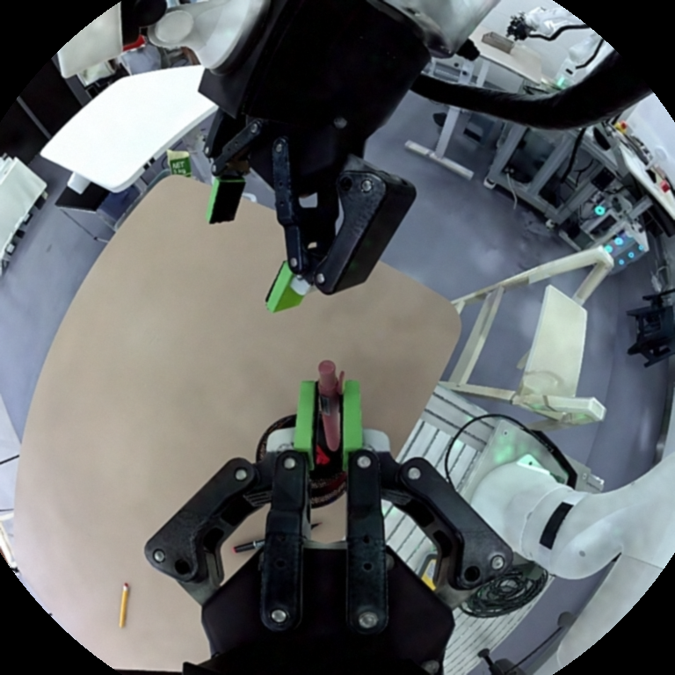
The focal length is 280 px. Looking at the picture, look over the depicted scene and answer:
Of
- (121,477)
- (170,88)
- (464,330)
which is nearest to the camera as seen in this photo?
(121,477)

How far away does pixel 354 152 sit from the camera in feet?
0.343

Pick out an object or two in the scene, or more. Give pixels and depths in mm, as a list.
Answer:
- dusty pink pen [325, 393]: 121 mm

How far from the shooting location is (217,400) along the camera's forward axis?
0.312 meters

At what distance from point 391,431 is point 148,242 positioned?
471mm

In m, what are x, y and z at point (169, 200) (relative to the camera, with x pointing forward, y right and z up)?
(0.388, -0.302, 0.245)

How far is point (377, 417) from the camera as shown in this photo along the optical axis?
0.309 metres

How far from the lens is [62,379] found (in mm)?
311

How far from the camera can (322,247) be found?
13.9 centimetres

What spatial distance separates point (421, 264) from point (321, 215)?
52.07 inches

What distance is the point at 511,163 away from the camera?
49.80 inches

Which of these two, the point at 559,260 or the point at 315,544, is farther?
the point at 559,260

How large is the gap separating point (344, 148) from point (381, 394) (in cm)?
26.7

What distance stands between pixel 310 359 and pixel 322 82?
0.282 m

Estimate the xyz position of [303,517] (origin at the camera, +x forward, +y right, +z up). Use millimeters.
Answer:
(78, -11, -60)

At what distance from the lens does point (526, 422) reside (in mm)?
1144

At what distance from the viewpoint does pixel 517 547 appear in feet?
0.782

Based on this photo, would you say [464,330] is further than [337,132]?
Yes
